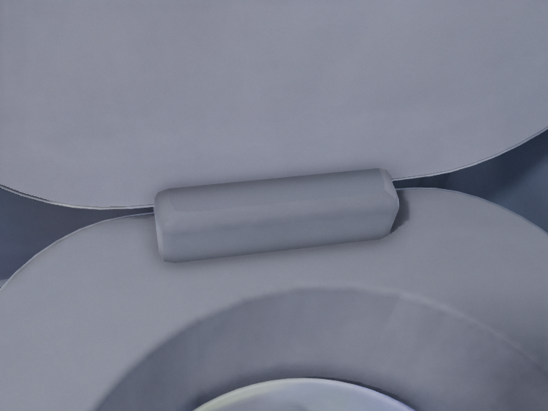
How far is point x=414, y=129 from me, looking through this camera? Answer: 0.259m
Work out how far point x=187, y=178 is from point x=62, y=19. Answer: 0.089m
What's the depth to point x=187, y=178? Answer: 0.255m
What depth does the camera see point x=346, y=148 at? Answer: 0.260m
